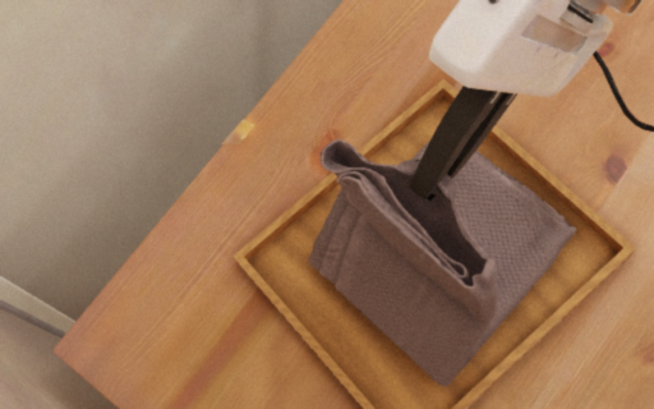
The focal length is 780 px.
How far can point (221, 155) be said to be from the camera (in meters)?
0.855

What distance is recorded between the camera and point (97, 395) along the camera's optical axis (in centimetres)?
102.5

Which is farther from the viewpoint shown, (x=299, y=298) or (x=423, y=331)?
(x=299, y=298)

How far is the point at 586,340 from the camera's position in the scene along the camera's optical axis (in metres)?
0.728

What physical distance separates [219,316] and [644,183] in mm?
448

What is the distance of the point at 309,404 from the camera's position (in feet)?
2.430

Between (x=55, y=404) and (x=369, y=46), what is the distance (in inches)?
20.17

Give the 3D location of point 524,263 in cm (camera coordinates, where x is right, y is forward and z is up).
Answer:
(18.7, 73.4, -5.6)

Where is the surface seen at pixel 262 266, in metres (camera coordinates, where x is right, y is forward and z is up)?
(-0.066, 0.791, -0.063)

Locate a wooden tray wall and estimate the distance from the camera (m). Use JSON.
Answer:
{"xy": [258, 242], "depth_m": 0.783}

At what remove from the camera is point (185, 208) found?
0.836 m

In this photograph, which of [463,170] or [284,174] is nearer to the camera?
[463,170]

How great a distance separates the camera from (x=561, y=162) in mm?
797

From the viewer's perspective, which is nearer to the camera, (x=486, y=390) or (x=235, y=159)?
(x=486, y=390)

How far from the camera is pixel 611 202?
2.540ft

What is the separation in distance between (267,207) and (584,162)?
33.1 cm

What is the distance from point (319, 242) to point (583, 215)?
0.848 feet

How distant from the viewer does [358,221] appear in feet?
2.231

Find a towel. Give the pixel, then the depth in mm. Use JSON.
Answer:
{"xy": [487, 240], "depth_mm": 754}
